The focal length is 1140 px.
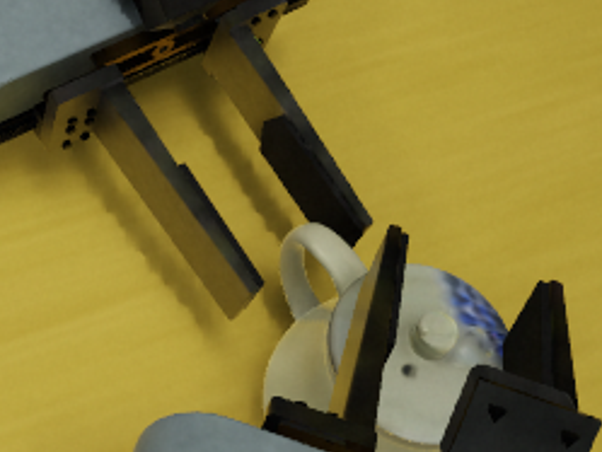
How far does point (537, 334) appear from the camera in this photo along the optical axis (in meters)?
0.34

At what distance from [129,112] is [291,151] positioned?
6.3 centimetres

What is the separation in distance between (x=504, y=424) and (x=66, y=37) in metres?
0.22

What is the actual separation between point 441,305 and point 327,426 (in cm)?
11.5

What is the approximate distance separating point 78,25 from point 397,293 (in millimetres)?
154

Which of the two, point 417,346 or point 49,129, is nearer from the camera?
point 417,346

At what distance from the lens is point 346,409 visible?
28.9cm

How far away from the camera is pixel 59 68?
1.303 feet

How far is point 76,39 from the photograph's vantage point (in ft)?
1.30

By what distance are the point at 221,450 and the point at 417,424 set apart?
0.392ft

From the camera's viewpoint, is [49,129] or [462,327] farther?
[49,129]

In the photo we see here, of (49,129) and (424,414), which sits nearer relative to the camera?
(424,414)

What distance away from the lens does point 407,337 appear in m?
0.37

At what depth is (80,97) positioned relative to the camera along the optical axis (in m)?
0.39

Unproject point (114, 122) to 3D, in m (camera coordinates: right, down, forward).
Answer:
(-0.066, -0.037, 0.404)

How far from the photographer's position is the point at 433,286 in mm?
388

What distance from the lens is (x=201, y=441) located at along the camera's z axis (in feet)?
0.85

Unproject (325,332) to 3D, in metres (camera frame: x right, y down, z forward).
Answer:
(0.008, 0.035, 0.384)

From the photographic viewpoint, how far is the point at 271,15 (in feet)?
1.42

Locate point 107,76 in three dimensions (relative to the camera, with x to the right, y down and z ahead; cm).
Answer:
(-6.8, -5.3, 39.8)
